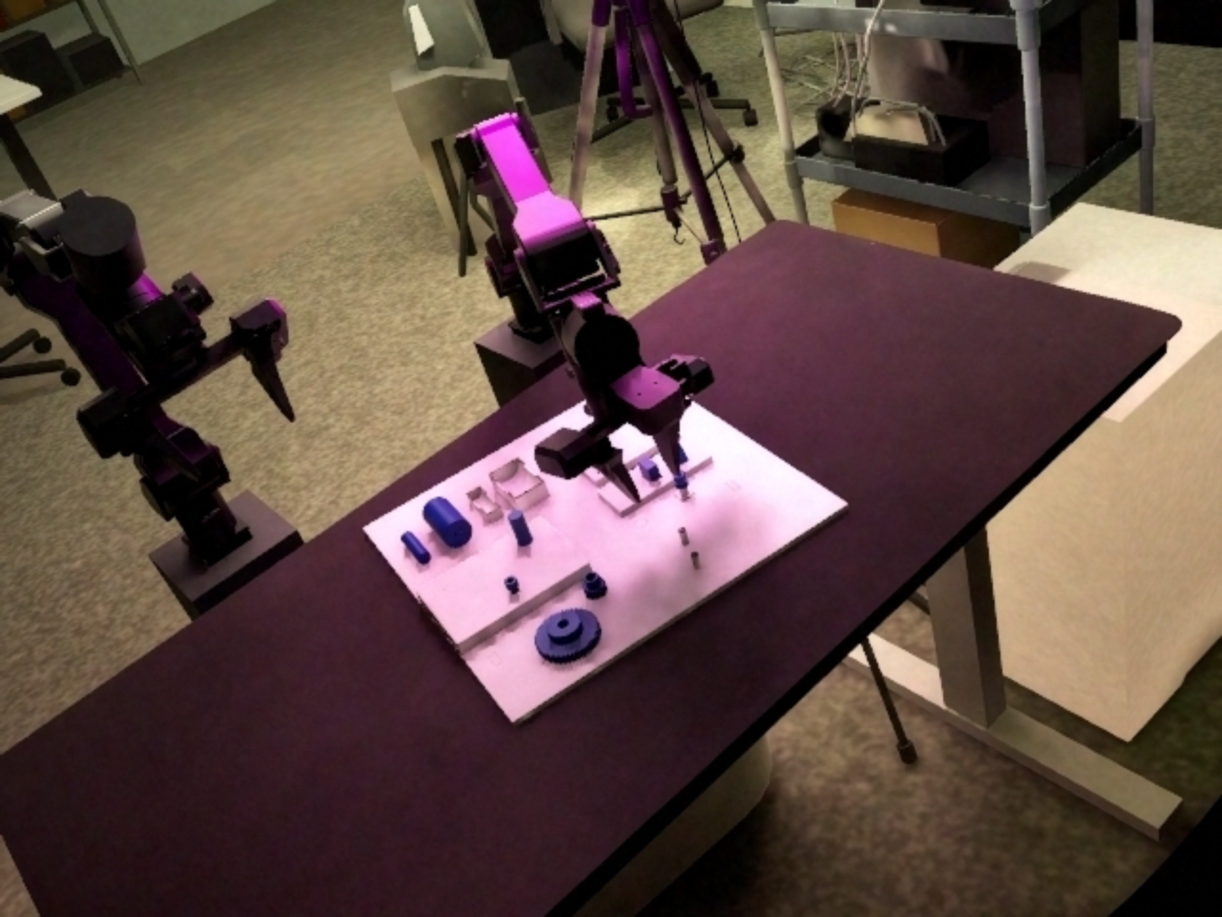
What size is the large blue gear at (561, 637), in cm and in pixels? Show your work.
Physical size ≈ 6.1 cm
Edges: (536, 646), (599, 625)
Size in pixels = √((599 − 536)² + (646 − 625)²) = 66 px
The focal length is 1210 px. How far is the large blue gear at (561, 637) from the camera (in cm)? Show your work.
Depth = focal length × physical size / size in pixels = 1210 × 6.1 / 66 = 111.8 cm
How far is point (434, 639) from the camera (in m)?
1.182
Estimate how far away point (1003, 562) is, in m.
1.793
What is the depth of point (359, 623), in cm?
123.1
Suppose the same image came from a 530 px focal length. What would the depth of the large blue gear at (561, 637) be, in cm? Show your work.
Depth = focal length × physical size / size in pixels = 530 × 6.1 / 66 = 49.0 cm
